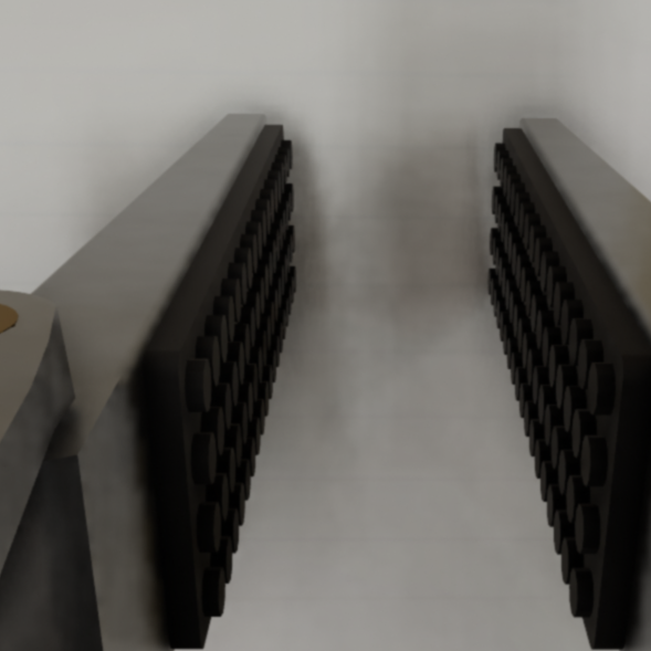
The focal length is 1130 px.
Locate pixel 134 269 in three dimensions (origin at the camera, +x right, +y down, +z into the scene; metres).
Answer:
(-0.012, -0.004, 0.076)

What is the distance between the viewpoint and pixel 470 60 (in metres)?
0.146

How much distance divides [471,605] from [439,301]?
4.3 cm

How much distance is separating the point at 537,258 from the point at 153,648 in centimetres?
4.5

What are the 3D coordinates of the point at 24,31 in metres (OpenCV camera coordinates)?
(-0.037, -0.036, 0.149)

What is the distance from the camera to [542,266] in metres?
0.089

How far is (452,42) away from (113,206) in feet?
0.157

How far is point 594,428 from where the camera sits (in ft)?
0.229

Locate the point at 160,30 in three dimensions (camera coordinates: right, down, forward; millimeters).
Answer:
(-20, -36, 148)

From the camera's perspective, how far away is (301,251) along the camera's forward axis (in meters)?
0.150

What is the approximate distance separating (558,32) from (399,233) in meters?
0.032

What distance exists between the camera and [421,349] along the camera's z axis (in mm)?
151

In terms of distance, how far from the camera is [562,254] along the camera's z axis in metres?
0.086

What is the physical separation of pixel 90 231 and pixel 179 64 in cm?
2.4

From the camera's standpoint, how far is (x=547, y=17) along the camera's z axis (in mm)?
145

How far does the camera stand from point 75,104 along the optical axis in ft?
0.490

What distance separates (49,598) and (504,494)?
0.109m

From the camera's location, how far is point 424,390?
0.152 meters
